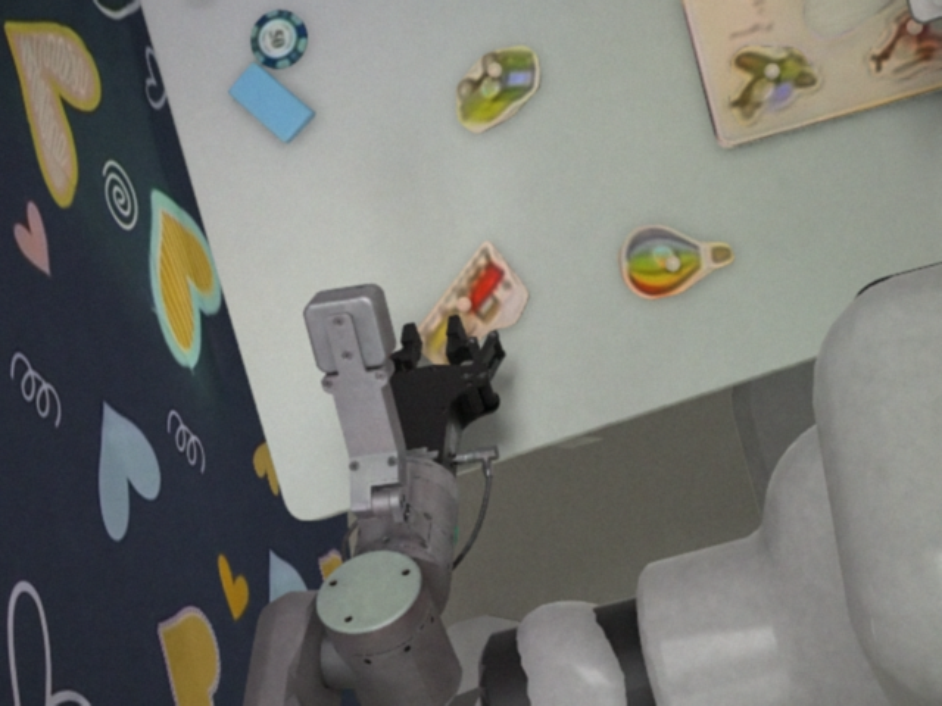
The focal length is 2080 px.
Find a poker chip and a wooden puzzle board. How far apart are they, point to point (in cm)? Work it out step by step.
Poker chip: pixel (273, 46), depth ≈ 141.9 cm
Wooden puzzle board: pixel (838, 40), depth ≈ 132.1 cm
Offset in the image plane ≈ 36.8 cm
Depth offset = 141.9 - 132.1 = 9.8 cm
Straight-line distance = sqrt(offset in the image plane^2 + depth offset^2) = sqrt(36.8^2 + 9.8^2) = 38.1 cm
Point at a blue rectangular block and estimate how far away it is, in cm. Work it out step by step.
Position in the image: (274, 100)
Edge pixels: (240, 76), (301, 129)
Apparent span = sqrt((301 - 240)^2 + (129 - 76)^2) = 81 px
Physical span ≈ 5.8 cm
Distance from the camera = focal length * physical span / apparent span = 2080 * 5.8 / 81 = 148.9 cm
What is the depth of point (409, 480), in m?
1.19
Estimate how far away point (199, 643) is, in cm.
128.3
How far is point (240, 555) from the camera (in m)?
1.39
